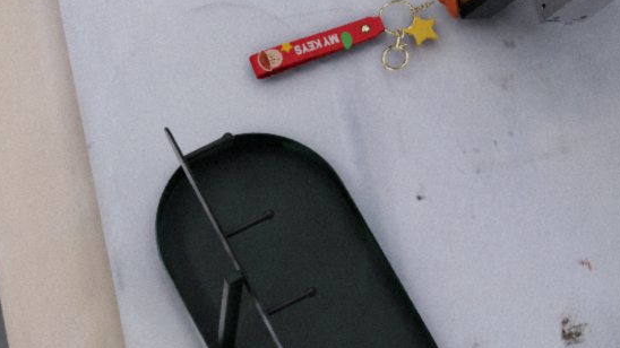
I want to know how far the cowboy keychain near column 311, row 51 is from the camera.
2.4 m

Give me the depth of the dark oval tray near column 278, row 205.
2.4 m

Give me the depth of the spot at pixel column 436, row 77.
2.4 m

